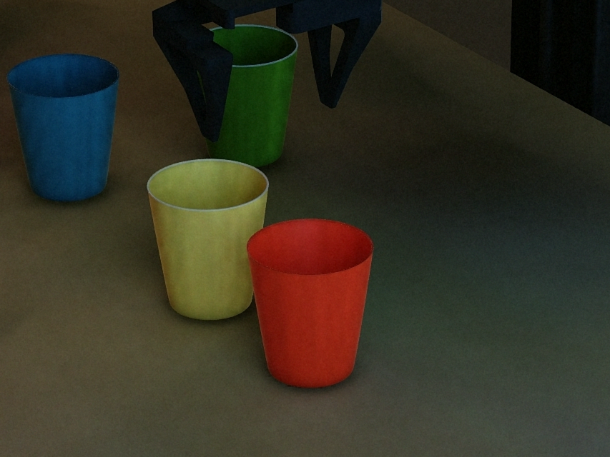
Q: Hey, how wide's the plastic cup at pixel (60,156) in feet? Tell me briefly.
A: About 0.2 ft, judging by the image.
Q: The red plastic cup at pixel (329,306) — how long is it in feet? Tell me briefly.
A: Around 0.4 ft, longest side.
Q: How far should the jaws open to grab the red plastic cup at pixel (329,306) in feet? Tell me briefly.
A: roughly 0.2 ft
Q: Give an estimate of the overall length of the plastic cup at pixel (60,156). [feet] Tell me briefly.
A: close to 0.4 ft
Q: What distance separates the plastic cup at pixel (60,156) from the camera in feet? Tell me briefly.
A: 6.7 ft.
